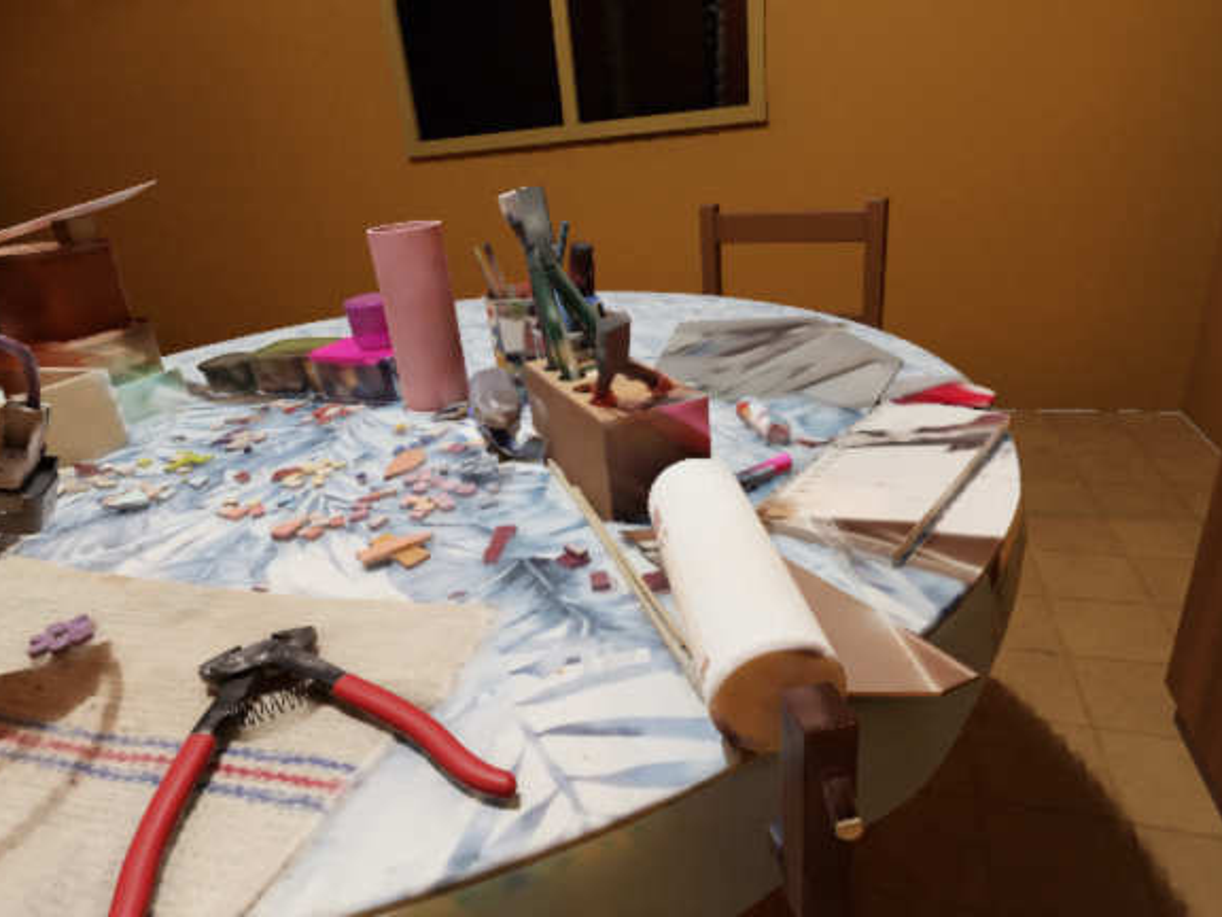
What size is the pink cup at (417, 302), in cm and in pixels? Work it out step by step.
Actual span: about 20.2 cm
Edges: (402, 223), (440, 411)
Apparent span = sqrt((440 - 402)^2 + (411 - 223)^2) = 192 px
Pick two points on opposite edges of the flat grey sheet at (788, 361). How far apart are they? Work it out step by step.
Actual span: about 27.8 cm
Edges: (664, 348), (896, 373)
Apparent span = sqrt((896 - 664)^2 + (373 - 348)^2) = 233 px
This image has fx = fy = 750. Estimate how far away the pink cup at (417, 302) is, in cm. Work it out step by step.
Depth = focal length * actual span / apparent span = 750 * 20.2 / 192 = 78.9 cm
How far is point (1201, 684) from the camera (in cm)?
116.9
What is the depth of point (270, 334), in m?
1.268
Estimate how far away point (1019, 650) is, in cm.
153.2
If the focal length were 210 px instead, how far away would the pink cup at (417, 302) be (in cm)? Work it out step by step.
Depth = focal length * actual span / apparent span = 210 * 20.2 / 192 = 22.1 cm
